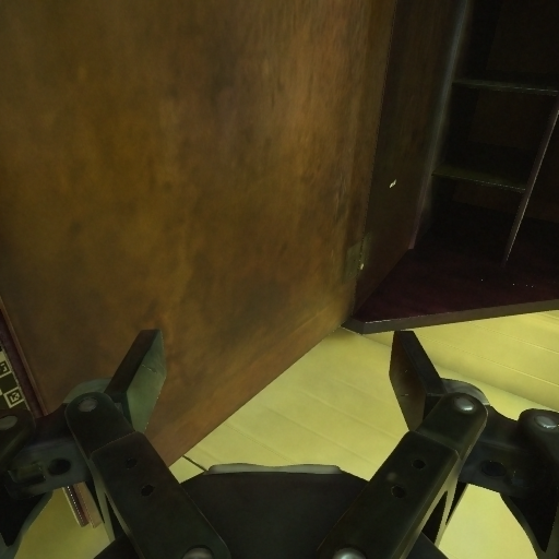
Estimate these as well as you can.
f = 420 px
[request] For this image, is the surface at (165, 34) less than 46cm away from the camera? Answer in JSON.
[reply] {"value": true}
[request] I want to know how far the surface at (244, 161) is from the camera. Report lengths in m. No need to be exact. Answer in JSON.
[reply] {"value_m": 0.27}
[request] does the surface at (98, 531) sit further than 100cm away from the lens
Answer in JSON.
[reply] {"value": false}
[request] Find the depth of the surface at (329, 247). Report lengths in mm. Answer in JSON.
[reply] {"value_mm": 399}
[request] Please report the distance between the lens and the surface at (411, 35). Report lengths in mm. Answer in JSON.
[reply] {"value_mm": 387}
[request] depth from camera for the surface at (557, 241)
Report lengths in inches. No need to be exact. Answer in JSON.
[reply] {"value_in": 28}
